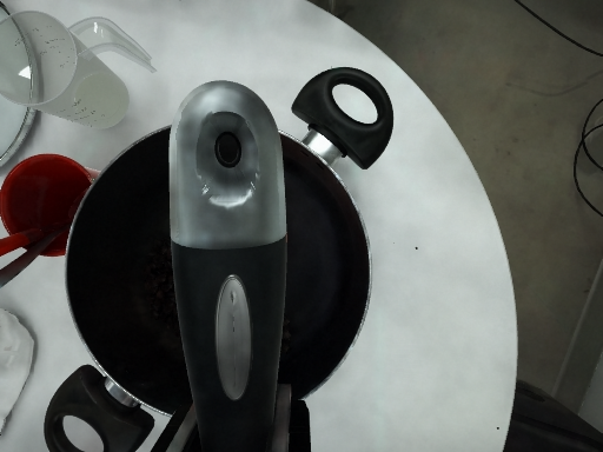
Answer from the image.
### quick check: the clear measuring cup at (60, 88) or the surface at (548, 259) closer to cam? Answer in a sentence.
The clear measuring cup at (60, 88) is nearer the lens.

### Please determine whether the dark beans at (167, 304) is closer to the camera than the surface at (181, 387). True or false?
false

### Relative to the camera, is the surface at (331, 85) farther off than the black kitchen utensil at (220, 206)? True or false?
true

